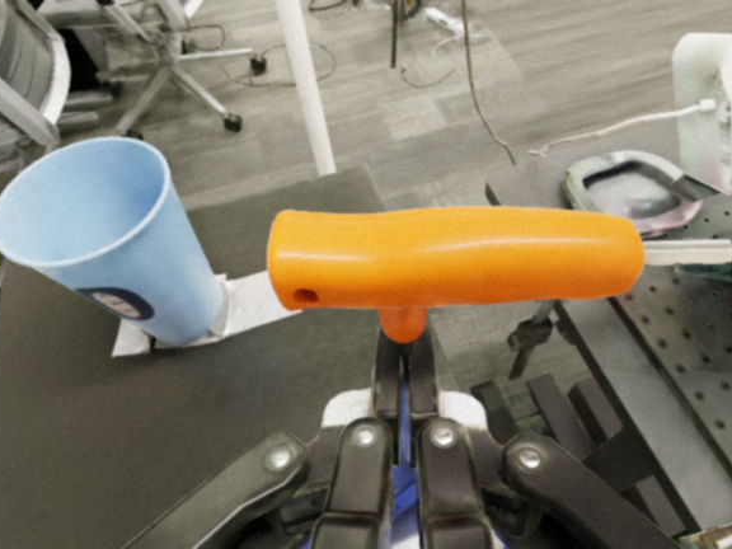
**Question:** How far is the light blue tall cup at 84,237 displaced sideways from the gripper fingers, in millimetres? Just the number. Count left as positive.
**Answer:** 206

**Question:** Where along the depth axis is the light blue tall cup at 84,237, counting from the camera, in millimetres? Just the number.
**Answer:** 305

